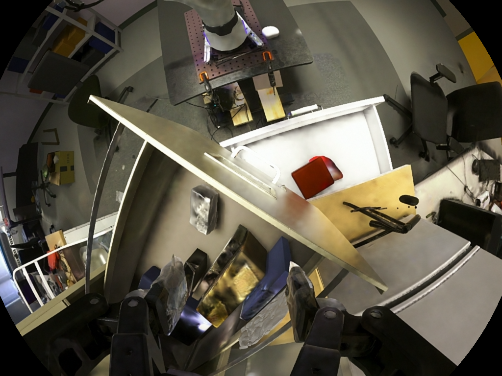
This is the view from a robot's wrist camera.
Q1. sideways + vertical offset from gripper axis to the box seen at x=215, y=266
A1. The gripper should go 0.066 meters left and 0.129 meters down.

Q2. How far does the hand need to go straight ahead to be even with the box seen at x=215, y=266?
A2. Looks like 0.260 meters.

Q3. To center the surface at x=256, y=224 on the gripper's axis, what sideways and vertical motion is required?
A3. In the tool frame, pointing the fingers straight at the surface at x=256, y=224 calls for a shift of 0.021 meters right and 0.048 meters down.

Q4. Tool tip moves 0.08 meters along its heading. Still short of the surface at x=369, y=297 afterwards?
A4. yes

